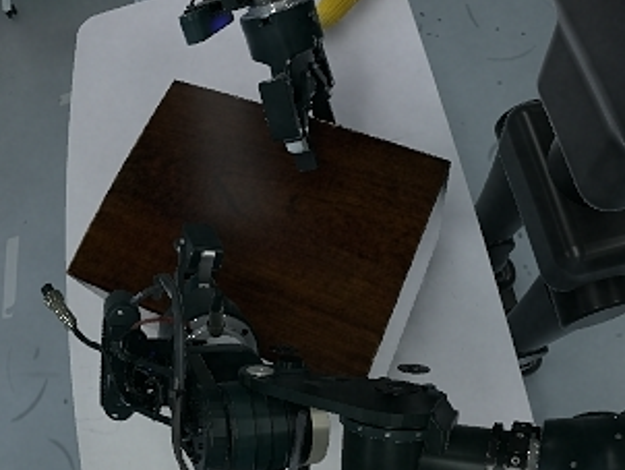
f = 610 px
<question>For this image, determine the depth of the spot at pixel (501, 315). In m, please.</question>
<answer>~0.743 m</answer>
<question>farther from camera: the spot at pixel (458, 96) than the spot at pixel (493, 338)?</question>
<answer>yes</answer>
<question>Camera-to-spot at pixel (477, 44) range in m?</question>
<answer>~1.831 m</answer>
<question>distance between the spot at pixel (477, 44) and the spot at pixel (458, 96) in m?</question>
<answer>~0.223 m</answer>
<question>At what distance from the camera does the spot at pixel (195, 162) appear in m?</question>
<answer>~0.645 m</answer>
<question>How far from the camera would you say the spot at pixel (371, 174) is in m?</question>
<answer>~0.612 m</answer>
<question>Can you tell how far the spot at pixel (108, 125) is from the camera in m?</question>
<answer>~0.943 m</answer>
